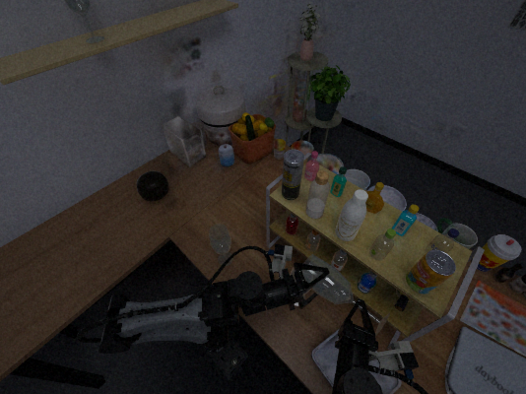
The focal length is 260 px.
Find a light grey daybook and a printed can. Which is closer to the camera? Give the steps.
Light grey daybook: at (476, 377), depth ≈ 74.1 cm
Printed can: at (427, 267), depth ≈ 52.5 cm
Depths: 52.5 < 74.1
Closer to the camera: printed can
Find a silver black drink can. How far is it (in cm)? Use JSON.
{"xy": [291, 185], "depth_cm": 71.5}
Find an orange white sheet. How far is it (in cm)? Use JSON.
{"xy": [511, 325], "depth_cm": 83.6}
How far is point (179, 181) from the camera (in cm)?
129.8
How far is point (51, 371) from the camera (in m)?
1.04
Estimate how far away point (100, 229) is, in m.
1.13
